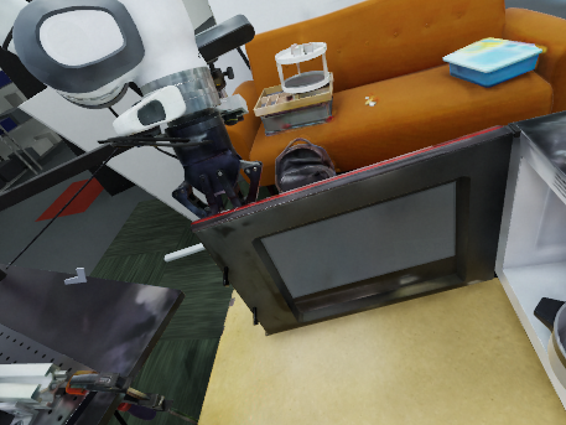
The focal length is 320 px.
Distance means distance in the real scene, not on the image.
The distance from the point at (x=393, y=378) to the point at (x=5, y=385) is fifty-four centimetres.
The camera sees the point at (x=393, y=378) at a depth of forty-six centimetres.
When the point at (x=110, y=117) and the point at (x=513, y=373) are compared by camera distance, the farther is the point at (x=110, y=117).
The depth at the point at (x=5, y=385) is forty-five centimetres.
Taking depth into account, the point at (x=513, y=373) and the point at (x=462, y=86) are one hundred fifty-seven centimetres apart.
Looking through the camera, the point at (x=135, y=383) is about one hundred forty-two centimetres away.
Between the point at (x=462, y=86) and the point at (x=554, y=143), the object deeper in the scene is the point at (x=462, y=86).
